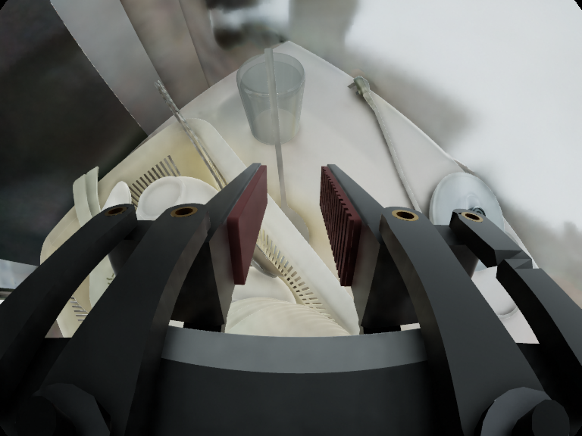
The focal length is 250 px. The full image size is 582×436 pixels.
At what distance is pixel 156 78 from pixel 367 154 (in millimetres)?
833

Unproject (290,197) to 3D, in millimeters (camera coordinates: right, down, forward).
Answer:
(0, -26, 318)

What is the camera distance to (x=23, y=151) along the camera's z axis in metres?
0.170

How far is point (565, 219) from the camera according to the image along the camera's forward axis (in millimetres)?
200

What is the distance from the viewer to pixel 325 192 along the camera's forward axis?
0.357 ft

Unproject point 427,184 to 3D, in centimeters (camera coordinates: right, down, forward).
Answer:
(20.4, -5.0, 32.6)

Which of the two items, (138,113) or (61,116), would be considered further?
(138,113)

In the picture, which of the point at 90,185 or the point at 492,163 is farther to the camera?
the point at 492,163

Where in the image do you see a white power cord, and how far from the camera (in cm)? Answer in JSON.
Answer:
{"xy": [358, 80], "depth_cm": 35.0}

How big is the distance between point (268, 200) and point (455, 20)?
30.2cm

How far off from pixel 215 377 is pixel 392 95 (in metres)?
0.433

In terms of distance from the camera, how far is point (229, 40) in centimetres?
55.4

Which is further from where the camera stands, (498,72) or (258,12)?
(258,12)

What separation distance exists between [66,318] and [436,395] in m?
0.320

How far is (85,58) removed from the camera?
0.175m

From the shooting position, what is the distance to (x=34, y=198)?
0.223 metres

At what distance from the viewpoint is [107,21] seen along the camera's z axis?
405 mm

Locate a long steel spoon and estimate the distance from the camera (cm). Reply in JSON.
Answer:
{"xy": [270, 66], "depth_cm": 22.3}

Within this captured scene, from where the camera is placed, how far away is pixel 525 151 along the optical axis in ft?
0.707
